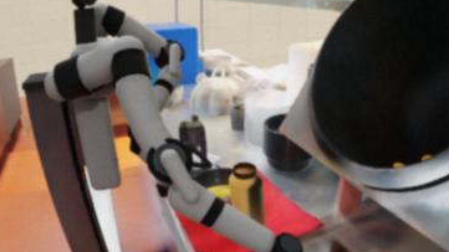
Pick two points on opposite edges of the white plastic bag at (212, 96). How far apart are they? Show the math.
Actual size: about 25.4 cm
Opposite edges: (206, 117), (223, 68)
Size in pixels = sqrt((223 - 206)^2 + (117 - 68)^2) = 52 px
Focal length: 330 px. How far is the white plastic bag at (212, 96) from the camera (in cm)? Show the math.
Depth = focal length * actual size / size in pixels = 330 * 25.4 / 52 = 161.2 cm
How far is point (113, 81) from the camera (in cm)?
63.4
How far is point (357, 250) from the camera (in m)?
0.75
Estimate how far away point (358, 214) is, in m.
0.90
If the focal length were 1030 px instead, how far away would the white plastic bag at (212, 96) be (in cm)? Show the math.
Depth = focal length * actual size / size in pixels = 1030 * 25.4 / 52 = 503.1 cm
